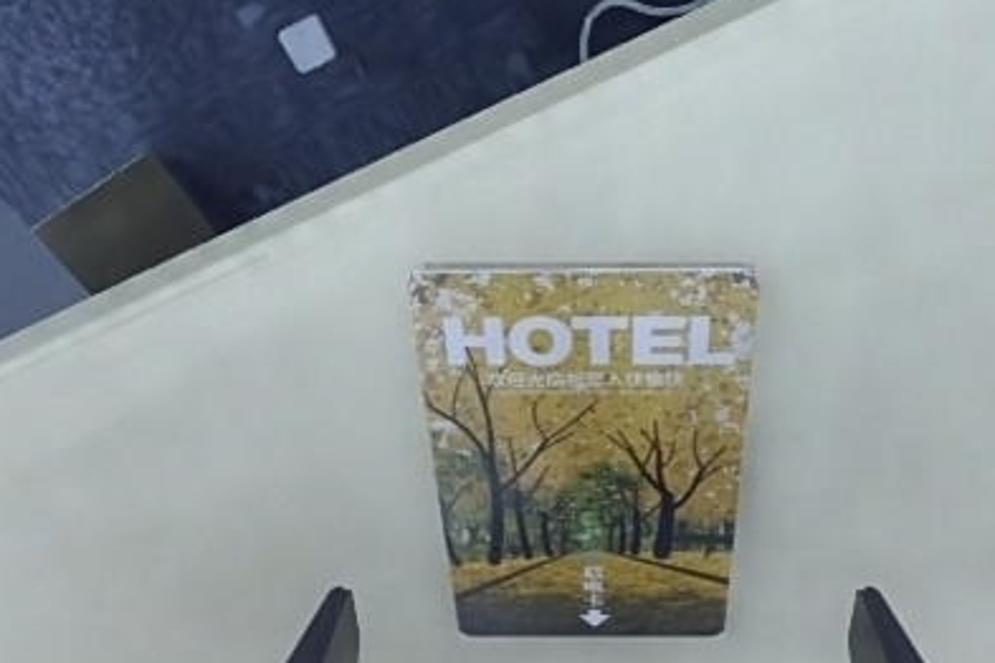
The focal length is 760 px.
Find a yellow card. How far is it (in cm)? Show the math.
Pixel: (586, 461)
Edges: (431, 452), (744, 452)
Size in the image = 744 - 431 = 313 px
Physical size: about 5.4 cm
Distance = focal length * physical size / size in the image = 760 * 5.4 / 313 = 13.1 cm
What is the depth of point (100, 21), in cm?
82.6
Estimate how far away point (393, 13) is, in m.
0.819
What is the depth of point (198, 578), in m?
0.151
